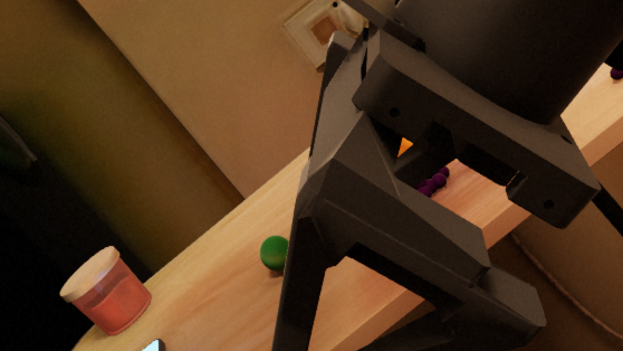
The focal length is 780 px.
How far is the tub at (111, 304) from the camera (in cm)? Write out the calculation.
Real span ≈ 6.1 cm
Opposite edges: (92, 321), (138, 279)
Apparent span = √((138 - 92)² + (321 - 279)²) = 62 px
Depth = focal length × real span / apparent span = 780 × 6.1 / 62 = 76.7 cm
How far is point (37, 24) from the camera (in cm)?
107.0
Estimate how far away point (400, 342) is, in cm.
20.7
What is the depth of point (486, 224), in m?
0.472
